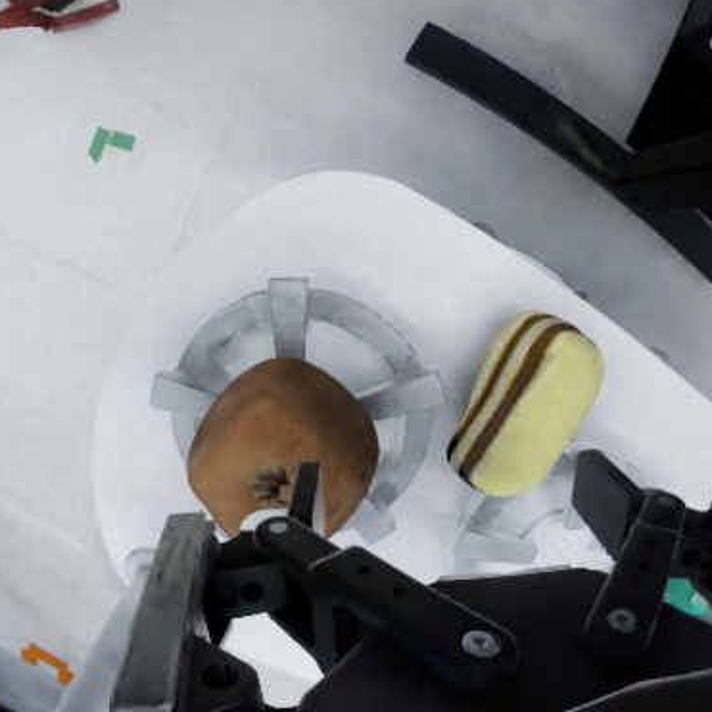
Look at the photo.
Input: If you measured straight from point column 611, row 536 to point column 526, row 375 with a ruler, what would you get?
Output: approx. 0.084 m
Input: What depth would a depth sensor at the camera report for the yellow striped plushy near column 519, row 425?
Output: approx. 0.197 m
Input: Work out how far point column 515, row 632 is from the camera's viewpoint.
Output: approx. 0.073 m
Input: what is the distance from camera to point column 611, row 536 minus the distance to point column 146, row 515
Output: approx. -0.133 m
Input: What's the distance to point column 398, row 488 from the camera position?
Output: approx. 0.242 m
